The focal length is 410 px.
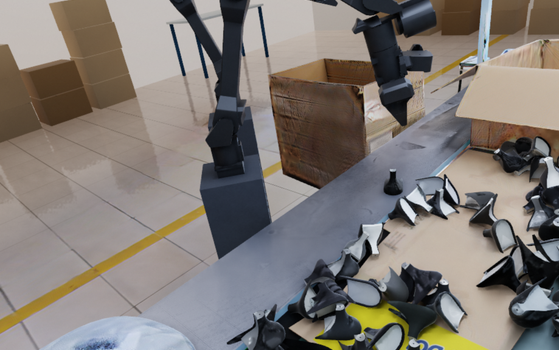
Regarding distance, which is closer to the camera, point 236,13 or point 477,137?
point 236,13

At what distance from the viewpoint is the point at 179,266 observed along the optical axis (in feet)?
7.027

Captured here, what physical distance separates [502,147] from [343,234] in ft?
1.650

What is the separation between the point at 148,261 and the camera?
2.220m

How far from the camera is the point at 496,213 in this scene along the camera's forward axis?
0.822 metres

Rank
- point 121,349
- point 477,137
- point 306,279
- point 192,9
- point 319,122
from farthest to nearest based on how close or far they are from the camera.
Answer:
point 319,122
point 192,9
point 477,137
point 306,279
point 121,349

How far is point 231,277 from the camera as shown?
74.7 cm

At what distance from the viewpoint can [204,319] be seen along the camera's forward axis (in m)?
0.663

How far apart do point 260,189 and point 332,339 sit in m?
0.396

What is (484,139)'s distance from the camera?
3.520ft

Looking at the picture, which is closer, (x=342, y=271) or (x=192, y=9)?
(x=342, y=271)

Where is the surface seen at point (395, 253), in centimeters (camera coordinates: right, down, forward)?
(21.5, 14.6, 75.4)

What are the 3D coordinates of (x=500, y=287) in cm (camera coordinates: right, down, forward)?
(35.1, 17.9, 64.4)

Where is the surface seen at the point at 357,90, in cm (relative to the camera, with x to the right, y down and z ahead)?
(21.5, -23.3, 114.0)

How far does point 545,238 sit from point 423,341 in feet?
1.058

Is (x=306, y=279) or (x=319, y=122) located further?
(x=319, y=122)

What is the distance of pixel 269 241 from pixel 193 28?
2.315ft

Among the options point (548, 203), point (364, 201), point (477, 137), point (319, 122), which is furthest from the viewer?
point (319, 122)

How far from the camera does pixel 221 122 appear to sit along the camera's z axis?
2.832ft

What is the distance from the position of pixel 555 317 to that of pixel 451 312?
0.425 feet

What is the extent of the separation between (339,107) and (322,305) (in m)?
0.742

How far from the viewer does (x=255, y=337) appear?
21.92 inches

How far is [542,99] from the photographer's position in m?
0.887
